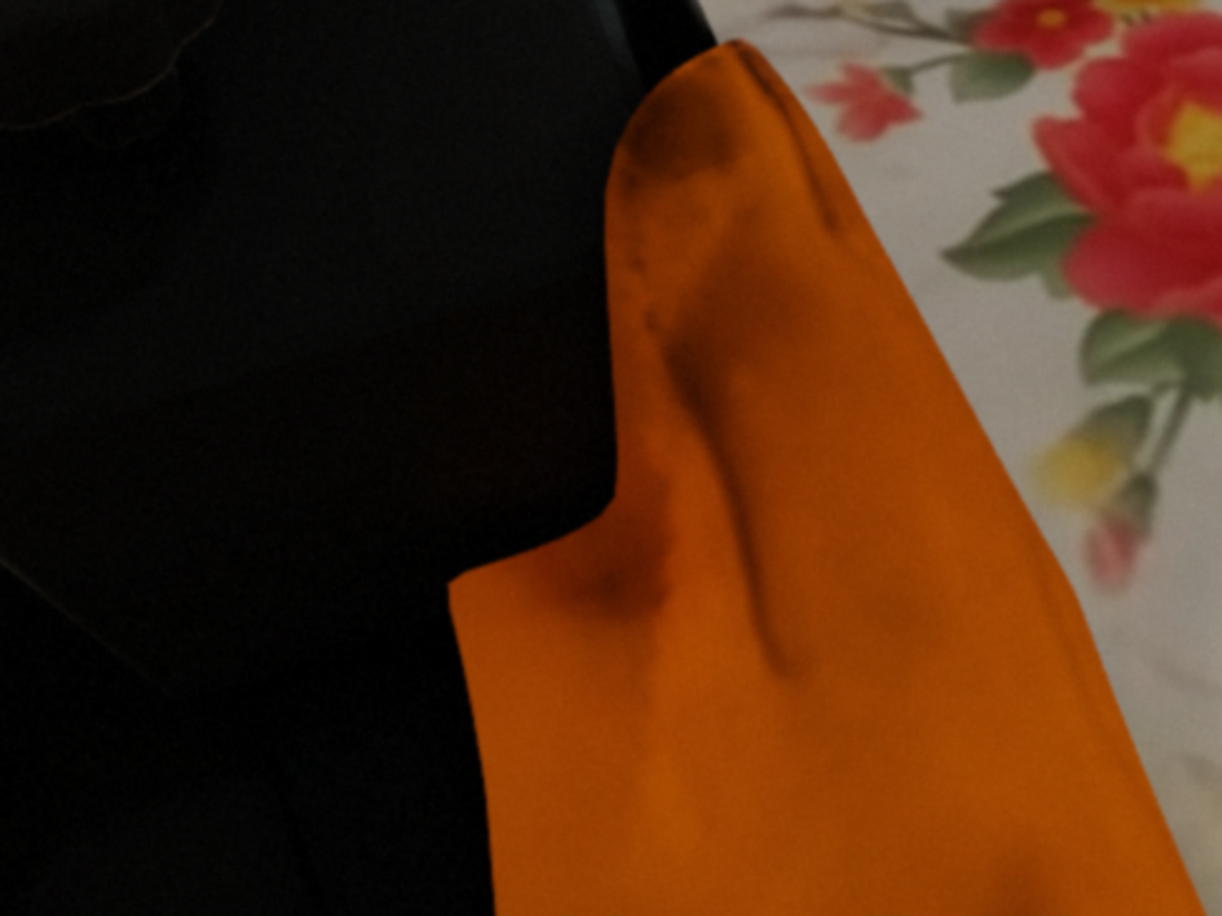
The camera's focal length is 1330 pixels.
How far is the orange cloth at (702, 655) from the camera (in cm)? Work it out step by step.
Actual size: about 10.2 cm
Opposite edges: (479, 749), (1033, 518)
Size in pixels = sqrt((1033 - 479)^2 + (749 - 518)^2) = 600 px
Distance from the camera = focal length * actual size / size in pixels = 1330 * 10.2 / 600 = 22.6 cm
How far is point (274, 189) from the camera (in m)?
0.195
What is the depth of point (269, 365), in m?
0.188
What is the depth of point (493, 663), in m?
0.234
